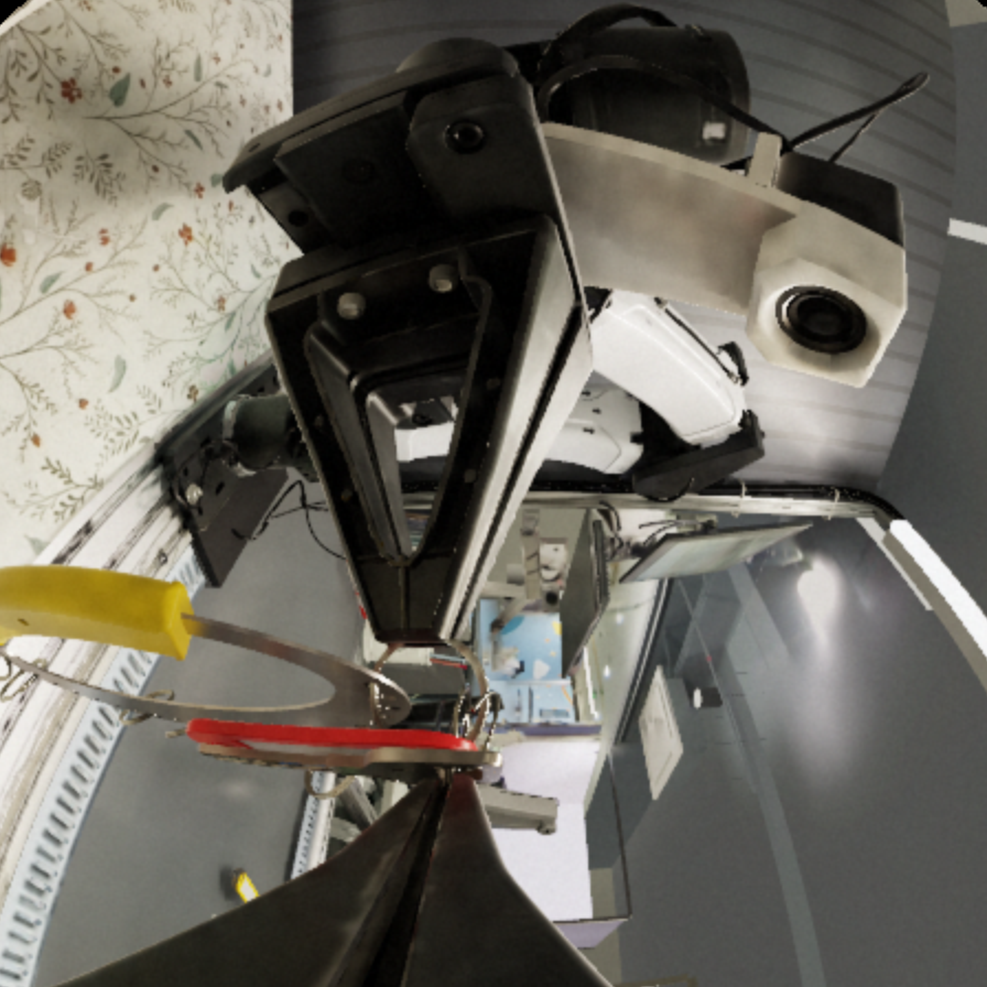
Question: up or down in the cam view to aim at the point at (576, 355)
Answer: up

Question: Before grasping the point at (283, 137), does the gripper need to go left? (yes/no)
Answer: yes

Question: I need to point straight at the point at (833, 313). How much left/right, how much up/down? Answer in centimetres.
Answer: right by 7.6 centimetres, up by 9.0 centimetres

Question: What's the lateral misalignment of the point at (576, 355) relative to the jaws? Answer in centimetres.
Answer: right by 2.5 centimetres

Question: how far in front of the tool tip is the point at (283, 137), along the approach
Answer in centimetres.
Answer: 1.9 centimetres

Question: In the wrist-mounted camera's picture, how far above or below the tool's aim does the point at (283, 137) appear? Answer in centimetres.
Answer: up by 12.4 centimetres

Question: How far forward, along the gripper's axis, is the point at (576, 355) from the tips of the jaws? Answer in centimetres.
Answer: 4.4 centimetres

